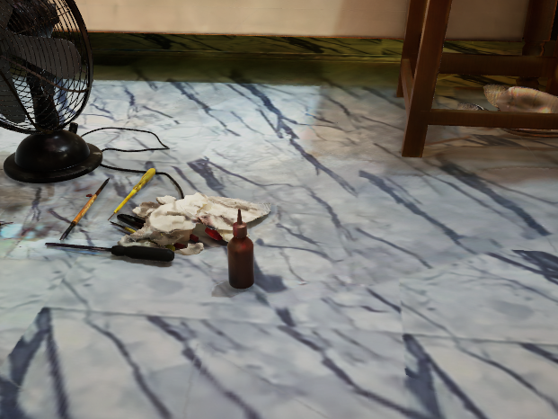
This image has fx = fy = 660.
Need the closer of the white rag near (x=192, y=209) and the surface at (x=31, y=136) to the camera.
Of the surface at (x=31, y=136) and the white rag near (x=192, y=209), the one nearer the lens is the white rag near (x=192, y=209).
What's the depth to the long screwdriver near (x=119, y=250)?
From where the picture was taken, the long screwdriver near (x=119, y=250) is about 1.24 metres away.
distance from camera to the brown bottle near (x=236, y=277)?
Measured from the camera, the brown bottle near (x=236, y=277) is 1.14 metres away.
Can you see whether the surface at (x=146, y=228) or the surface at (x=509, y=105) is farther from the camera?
Between the surface at (x=509, y=105) and the surface at (x=146, y=228), the one that lies farther from the camera is the surface at (x=509, y=105).
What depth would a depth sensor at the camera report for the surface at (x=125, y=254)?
From the look of it, the surface at (x=125, y=254) is 1.24 metres from the camera.
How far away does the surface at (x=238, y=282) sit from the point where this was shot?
The surface at (x=238, y=282) sits 1.15 metres from the camera.
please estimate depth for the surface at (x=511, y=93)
The surface at (x=511, y=93) sits 1.75 metres from the camera.
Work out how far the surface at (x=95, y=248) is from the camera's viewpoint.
The distance from the camera to the surface at (x=95, y=248) is 1.25 metres.
